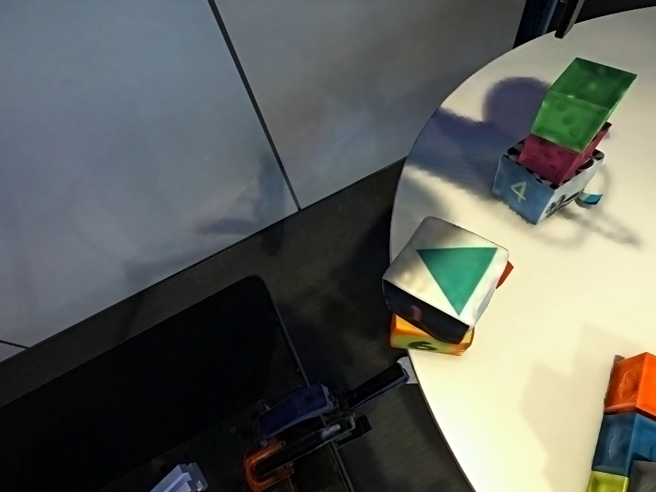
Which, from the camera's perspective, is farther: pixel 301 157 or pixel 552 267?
pixel 301 157

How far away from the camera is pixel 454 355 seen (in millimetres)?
392

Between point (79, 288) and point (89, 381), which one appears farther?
point (79, 288)

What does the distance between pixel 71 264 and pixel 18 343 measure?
1.627 feet

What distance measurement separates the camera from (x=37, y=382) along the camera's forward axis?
4.278ft

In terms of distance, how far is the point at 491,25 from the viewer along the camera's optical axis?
1.15m

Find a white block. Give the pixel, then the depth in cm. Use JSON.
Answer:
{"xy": [446, 273], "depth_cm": 27.6}

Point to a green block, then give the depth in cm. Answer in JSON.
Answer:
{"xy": [581, 106], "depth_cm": 31.2}

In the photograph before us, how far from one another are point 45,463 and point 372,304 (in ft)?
3.14

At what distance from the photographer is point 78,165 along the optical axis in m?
0.91

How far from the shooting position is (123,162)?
37.67 inches

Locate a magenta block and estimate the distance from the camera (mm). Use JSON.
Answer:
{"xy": [558, 161], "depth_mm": 370}

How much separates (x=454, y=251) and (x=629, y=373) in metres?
0.23

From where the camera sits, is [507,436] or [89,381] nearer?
[507,436]

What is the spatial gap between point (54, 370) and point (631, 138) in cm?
182.1

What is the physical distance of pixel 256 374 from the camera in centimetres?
37.5

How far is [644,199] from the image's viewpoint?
0.44 m

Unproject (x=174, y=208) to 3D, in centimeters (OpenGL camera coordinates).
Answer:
(-52.0, 12.6, -115.8)

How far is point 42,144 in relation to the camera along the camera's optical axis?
83.3 cm

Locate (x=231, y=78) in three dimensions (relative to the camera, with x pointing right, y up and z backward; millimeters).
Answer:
(-259, 447, -911)
